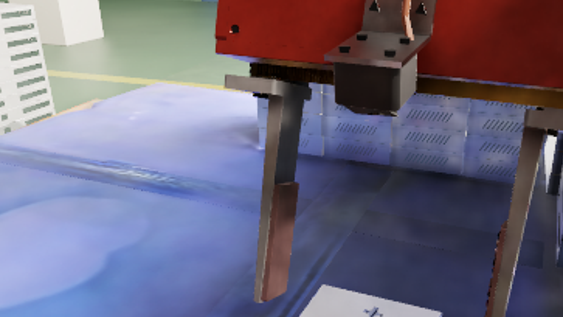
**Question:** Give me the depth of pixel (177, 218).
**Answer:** I'd estimate 0.580 meters.

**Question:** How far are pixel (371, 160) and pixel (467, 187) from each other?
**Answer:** Around 0.131 meters.

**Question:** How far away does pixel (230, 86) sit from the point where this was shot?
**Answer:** Roughly 0.243 meters.

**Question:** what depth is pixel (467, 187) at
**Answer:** That's 0.631 meters.

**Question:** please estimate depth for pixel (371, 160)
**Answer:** I'd estimate 0.702 meters.

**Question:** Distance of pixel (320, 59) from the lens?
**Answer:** Estimated at 0.220 meters.

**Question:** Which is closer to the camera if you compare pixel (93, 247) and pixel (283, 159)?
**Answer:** Going with pixel (283, 159).

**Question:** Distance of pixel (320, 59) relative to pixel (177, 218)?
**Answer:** I'd say 0.393 meters.

